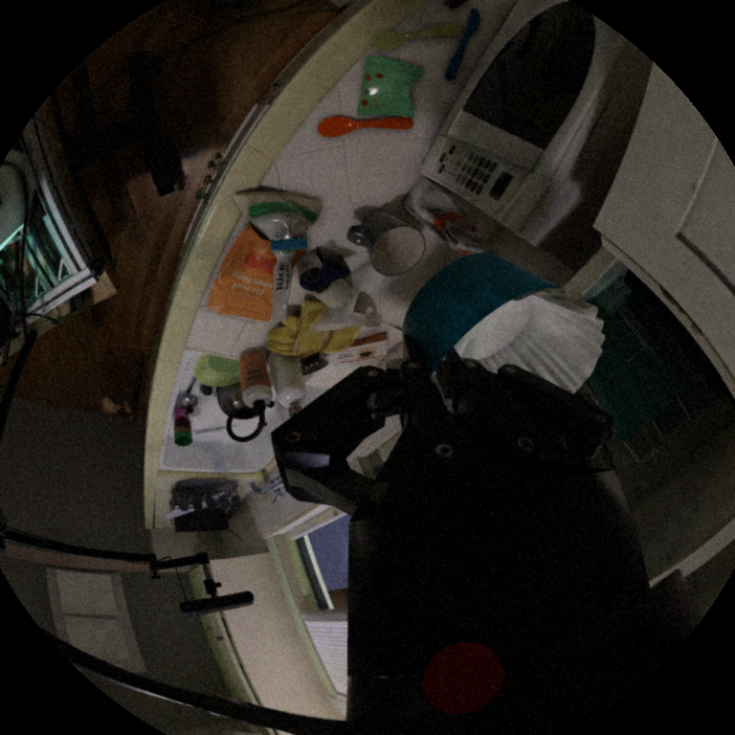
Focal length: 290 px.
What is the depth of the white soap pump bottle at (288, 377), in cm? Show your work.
Physical size ≈ 6.8 cm
Endpoints: (272, 381), (302, 374)
Apparent size = √((302 - 272)² + (381 - 374)²) = 31 px
Distance from the camera = focal length · physical size / apparent size = 290 · 6.8 / 31 = 63.6 cm
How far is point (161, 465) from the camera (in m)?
0.89
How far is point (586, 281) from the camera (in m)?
0.23
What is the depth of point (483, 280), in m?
0.13
